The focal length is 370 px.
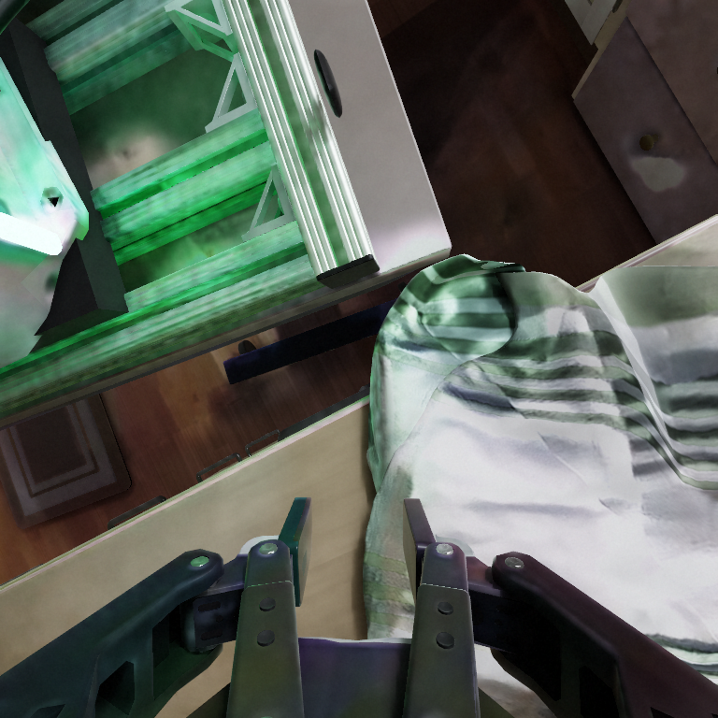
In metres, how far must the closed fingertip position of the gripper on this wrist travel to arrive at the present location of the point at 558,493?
0.10

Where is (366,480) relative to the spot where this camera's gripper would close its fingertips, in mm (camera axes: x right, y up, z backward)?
(5, 2, -43)

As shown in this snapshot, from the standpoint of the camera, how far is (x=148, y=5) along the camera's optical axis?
24.3 cm

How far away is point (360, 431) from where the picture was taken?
19.8 cm

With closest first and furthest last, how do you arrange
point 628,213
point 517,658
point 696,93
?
point 517,658
point 696,93
point 628,213

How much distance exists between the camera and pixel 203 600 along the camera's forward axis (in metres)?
0.10

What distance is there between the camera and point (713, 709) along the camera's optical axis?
0.06 meters

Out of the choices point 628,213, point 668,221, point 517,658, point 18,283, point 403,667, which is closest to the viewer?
point 403,667

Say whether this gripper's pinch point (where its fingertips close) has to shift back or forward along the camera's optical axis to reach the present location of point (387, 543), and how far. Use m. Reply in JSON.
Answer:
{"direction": "forward", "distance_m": 0.034}

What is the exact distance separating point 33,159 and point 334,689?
315 millimetres

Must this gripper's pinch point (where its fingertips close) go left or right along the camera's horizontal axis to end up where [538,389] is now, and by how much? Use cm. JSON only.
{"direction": "right", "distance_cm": 8.5}

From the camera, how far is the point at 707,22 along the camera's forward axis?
0.60m

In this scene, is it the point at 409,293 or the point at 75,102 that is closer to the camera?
the point at 409,293

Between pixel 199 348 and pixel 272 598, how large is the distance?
260mm

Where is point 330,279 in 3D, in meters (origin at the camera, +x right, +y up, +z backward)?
(-0.018, 0.051, -0.238)

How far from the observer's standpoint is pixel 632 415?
16.9 cm

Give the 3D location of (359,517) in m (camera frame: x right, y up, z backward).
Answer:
(0.000, -0.085, -0.200)

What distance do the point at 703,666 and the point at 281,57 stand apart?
38.7 cm

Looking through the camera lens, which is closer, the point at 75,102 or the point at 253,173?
the point at 253,173

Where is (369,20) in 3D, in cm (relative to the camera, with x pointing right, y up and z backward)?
(0.7, 23.3, -25.6)

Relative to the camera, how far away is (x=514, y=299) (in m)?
0.17

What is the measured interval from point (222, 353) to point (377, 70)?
106.9 cm

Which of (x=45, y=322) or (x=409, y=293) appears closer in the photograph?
(x=409, y=293)

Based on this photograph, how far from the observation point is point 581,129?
39.56 inches

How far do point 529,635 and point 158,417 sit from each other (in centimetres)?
137.0

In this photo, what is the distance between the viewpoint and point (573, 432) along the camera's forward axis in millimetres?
174

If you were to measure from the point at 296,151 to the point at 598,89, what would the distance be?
3.406ft
